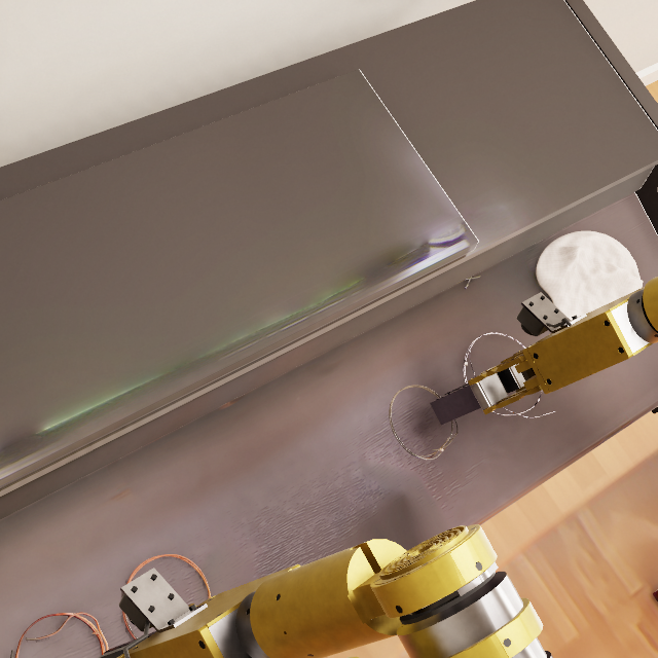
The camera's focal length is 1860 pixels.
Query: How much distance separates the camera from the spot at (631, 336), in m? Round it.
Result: ~1.4 m
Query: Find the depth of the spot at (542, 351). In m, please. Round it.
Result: ~1.5 m
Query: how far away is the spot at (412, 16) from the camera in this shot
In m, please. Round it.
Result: ~2.0 m
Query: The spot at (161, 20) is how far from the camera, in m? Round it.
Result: ~1.5 m
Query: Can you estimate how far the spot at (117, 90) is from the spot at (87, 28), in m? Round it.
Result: ~0.2 m
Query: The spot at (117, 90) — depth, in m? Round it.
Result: ~1.6 m
